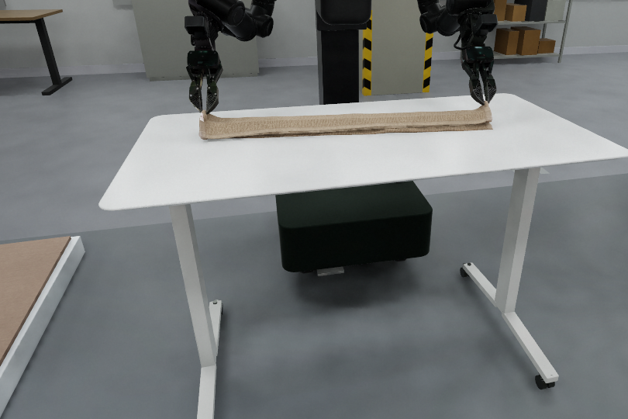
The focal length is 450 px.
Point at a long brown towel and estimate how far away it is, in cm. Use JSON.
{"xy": [467, 119], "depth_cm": 125.4}
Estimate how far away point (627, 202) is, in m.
2.53
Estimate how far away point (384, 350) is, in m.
1.55
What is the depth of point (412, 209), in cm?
178.1
